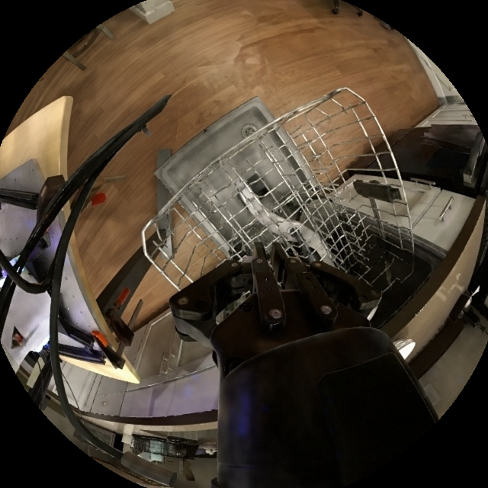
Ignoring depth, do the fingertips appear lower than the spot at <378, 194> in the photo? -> Yes.
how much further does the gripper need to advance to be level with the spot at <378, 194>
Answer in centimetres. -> Something like 21.6 cm.
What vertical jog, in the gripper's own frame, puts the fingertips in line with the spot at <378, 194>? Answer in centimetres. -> Go 5.0 cm up.
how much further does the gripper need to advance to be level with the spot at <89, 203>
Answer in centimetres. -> Something like 13.4 cm.
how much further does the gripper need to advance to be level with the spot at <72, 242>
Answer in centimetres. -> Something like 4.0 cm.
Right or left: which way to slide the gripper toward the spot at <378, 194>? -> Looks like right.
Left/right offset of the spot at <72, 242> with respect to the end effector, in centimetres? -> Approximately 30.0 cm left.
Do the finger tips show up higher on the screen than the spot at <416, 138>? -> No.
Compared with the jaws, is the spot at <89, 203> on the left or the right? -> That's left.
